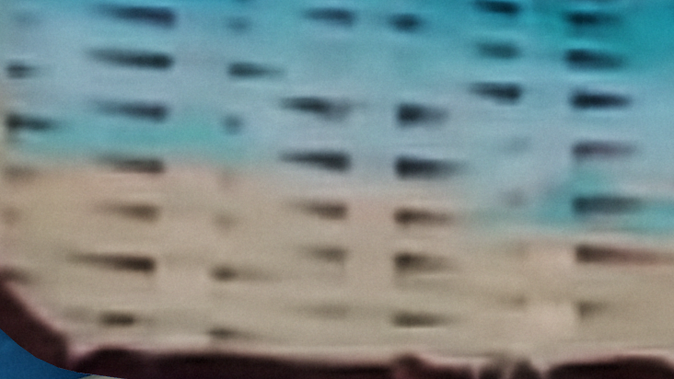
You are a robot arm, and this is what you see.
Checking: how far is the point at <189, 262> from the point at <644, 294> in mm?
77
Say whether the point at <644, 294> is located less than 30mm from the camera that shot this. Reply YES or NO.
NO
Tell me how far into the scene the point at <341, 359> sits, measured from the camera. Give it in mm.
76
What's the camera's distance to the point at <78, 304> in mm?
77
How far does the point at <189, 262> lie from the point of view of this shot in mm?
78
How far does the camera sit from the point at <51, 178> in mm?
79
